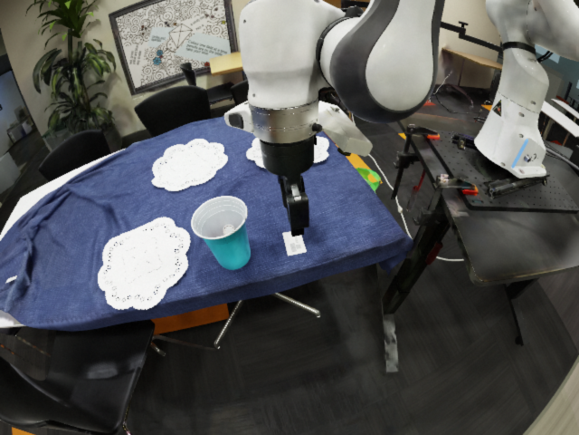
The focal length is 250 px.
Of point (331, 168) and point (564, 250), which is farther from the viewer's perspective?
point (331, 168)

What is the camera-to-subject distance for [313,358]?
3.209 ft

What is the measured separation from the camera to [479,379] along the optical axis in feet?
2.531

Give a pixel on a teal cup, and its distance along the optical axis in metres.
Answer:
(232, 243), 0.401 metres

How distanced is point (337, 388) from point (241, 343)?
0.482 metres

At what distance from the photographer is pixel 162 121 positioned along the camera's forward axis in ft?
4.265

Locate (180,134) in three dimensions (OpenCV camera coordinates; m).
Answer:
(-0.430, -0.327, 0.886)

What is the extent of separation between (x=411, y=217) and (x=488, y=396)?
1.181 metres

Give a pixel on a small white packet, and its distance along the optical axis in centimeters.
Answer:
[294, 243], 49.3 centimeters

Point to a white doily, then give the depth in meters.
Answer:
[201, 174], 0.684 meters

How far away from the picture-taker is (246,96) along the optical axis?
3.943 feet

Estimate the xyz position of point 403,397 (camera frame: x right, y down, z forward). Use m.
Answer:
(0.490, 0.774, 0.805)

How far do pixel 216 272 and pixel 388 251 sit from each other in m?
0.359

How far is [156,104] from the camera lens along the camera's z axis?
1.224 meters

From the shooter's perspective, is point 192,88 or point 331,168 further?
point 192,88

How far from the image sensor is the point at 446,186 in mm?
404

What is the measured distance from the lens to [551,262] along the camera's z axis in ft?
0.939

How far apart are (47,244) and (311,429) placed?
1187 millimetres

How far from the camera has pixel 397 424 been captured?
724 millimetres

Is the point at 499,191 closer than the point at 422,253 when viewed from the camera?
Yes
